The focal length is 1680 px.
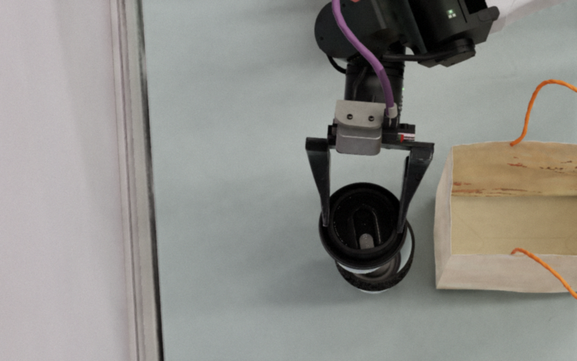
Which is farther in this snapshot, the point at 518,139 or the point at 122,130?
the point at 122,130

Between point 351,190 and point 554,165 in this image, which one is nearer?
point 351,190

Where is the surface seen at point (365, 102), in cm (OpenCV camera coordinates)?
(7.3, -7.3, 157.9)

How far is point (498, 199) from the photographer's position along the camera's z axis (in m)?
1.990

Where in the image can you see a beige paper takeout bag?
(529,236)

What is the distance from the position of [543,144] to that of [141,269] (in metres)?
0.531

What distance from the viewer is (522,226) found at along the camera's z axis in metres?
1.984

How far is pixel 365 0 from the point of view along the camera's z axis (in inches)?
62.07

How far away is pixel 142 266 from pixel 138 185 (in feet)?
0.327

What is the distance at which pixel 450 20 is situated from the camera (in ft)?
5.288

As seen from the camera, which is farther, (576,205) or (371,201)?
(576,205)

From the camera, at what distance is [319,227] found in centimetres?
171.4

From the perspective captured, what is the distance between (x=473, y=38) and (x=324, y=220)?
235 mm

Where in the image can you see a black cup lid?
(378, 223)

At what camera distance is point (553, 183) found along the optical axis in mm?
1920

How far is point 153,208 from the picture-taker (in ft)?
6.631

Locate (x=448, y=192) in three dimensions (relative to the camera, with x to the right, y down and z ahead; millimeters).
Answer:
(166, 13, 1743)

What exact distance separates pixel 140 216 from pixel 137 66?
188mm

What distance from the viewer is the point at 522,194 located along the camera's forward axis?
6.472 ft
